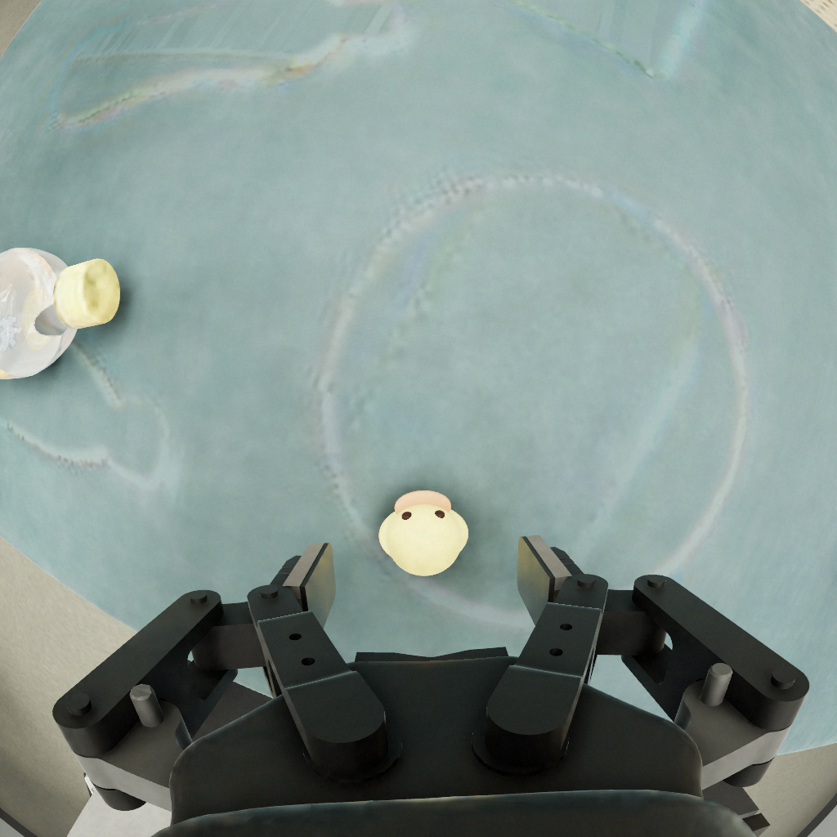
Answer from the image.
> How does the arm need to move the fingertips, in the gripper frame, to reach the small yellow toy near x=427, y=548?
1 mm right, 3 mm up, 9 mm forward.
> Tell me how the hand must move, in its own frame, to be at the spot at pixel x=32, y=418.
229 mm left, 48 mm up, 43 mm forward.
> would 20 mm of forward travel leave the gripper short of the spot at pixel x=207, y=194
Yes.
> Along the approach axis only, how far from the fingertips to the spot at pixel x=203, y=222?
About 44 mm.
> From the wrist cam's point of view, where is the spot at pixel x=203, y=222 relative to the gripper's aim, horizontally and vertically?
106 mm left, 143 mm up.
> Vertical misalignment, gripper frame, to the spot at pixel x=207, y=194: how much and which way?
158 mm up.
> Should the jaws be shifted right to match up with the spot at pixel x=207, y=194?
No.
